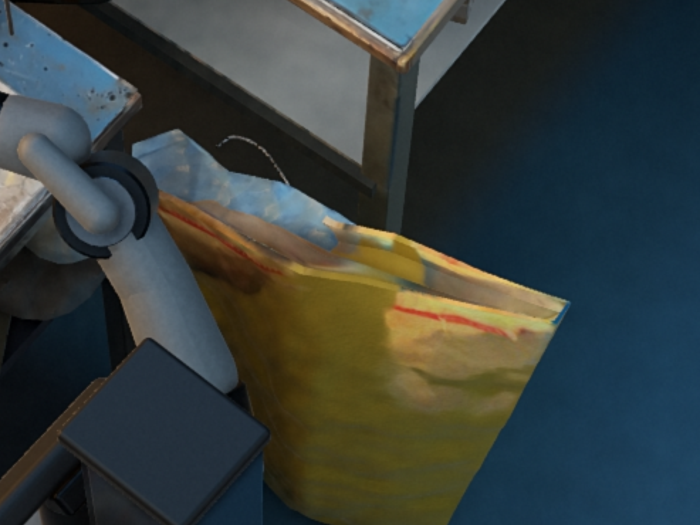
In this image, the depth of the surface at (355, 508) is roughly 311 centimeters.
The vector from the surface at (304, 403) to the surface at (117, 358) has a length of 39 centimeters.
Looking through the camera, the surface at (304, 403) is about 280 centimeters away.
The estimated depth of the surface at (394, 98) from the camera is 275 centimeters.
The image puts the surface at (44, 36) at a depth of 260 centimeters.
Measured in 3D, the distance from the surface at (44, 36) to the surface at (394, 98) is 39 centimeters.
